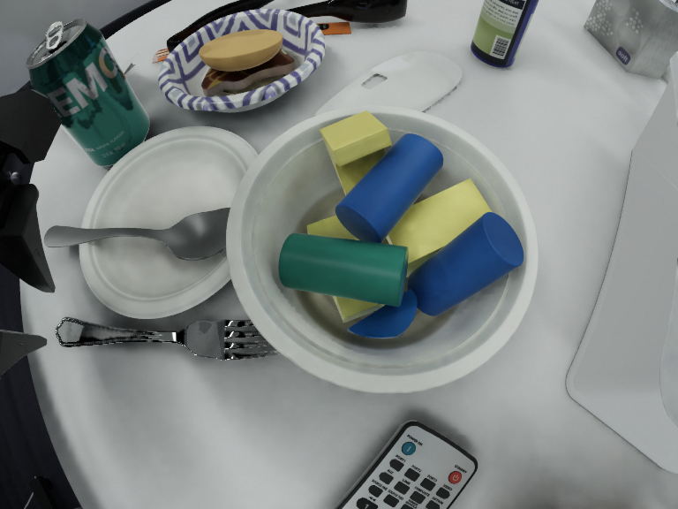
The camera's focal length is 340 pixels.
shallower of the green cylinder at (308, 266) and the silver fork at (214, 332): the green cylinder
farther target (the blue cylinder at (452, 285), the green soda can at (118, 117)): the green soda can
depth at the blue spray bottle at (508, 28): 24.5cm
